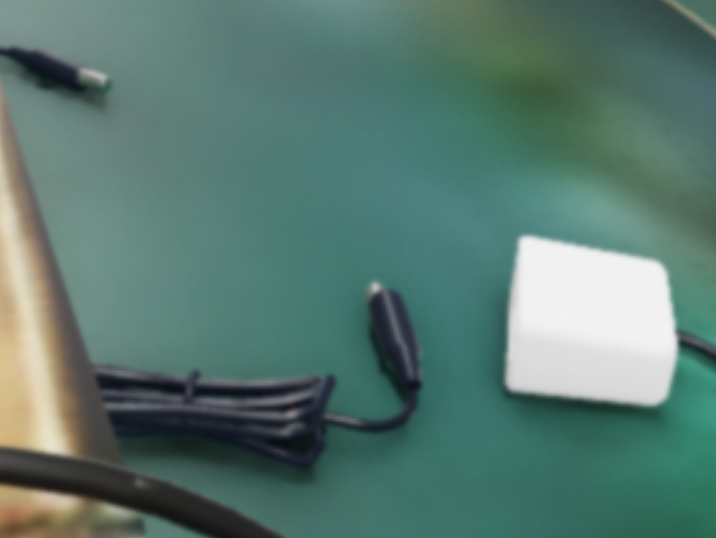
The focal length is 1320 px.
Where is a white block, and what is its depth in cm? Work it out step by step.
Position in the image: (575, 293)
Edge pixels: (510, 312), (674, 330)
Apparent span = √((674 − 510)² + (330 − 312)²) = 165 px
True span ≈ 3.7 cm
Depth = focal length × true span / apparent span = 1320 × 3.7 / 165 = 29.6 cm
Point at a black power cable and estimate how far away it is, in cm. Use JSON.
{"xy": [257, 414], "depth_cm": 27.3}
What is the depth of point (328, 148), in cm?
40.9
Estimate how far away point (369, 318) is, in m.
0.329
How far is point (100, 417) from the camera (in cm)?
17.5
